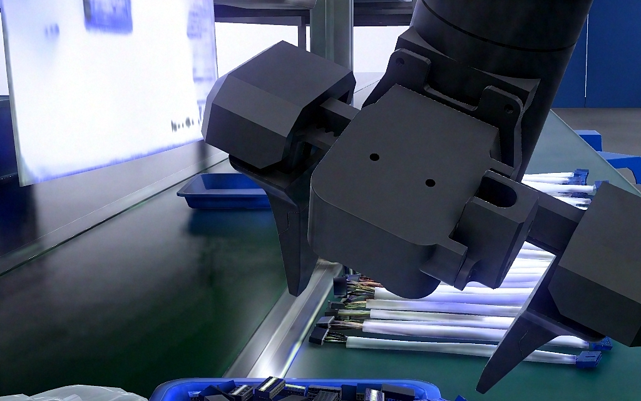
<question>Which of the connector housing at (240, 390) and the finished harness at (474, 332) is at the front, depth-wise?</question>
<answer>connector housing</answer>
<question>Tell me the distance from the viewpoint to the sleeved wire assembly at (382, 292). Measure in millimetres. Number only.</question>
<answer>908</answer>
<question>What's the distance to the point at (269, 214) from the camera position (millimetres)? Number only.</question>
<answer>1538</answer>
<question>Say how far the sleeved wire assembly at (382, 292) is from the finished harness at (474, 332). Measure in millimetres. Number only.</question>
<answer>100</answer>
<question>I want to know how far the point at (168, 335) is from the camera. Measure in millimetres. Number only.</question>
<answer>920</answer>
